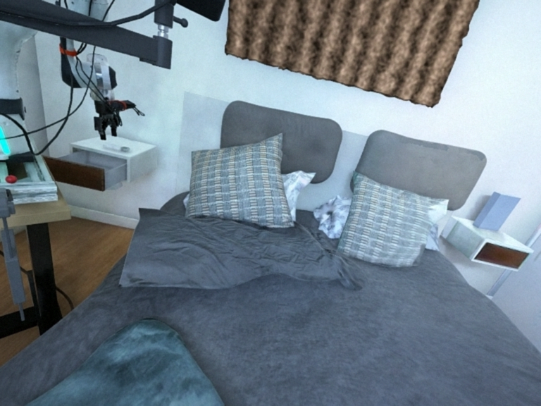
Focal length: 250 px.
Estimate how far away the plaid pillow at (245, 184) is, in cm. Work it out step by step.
Physical size: about 42.0 cm
Edge pixels: (189, 192), (283, 180)
Apparent size = sqrt((283 - 189)^2 + (192 - 180)^2) = 95 px
Distance from the camera = focal length * physical size / apparent size = 250 * 42.0 / 95 = 110.5 cm
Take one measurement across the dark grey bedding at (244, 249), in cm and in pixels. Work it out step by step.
Physical size: about 74.0 cm
Edge pixels: (129, 247), (337, 252)
Apparent size = sqrt((337 - 129)^2 + (252 - 247)^2) = 208 px
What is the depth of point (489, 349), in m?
0.788
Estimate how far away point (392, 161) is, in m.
1.328
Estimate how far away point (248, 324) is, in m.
0.722
